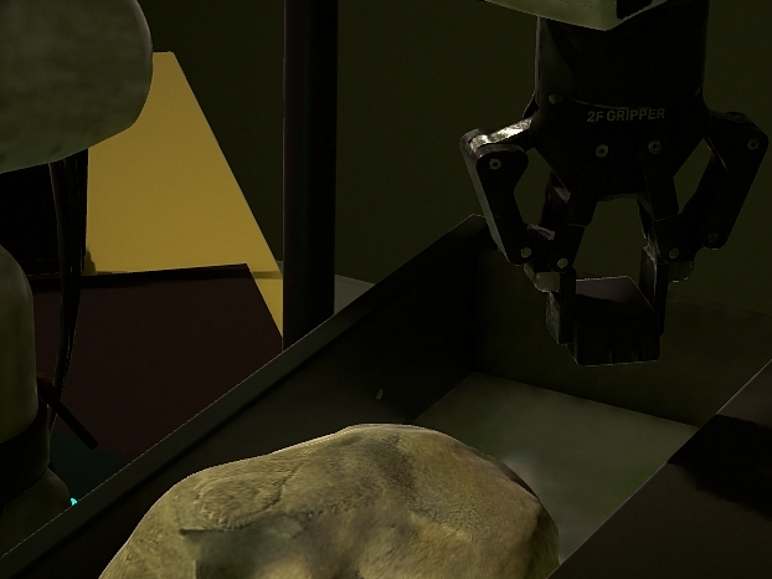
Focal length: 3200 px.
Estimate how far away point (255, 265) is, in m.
2.420
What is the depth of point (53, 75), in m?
1.646
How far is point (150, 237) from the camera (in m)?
2.455
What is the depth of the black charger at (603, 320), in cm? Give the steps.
True size ≈ 3.9 cm
Opposite edges: (572, 323), (658, 317)
Size in pixels = √((658 − 572)² + (323 − 317)²) = 86 px
Distance from the camera = focal length × true size / size in pixels = 3200 × 3.9 / 86 = 145.1 cm
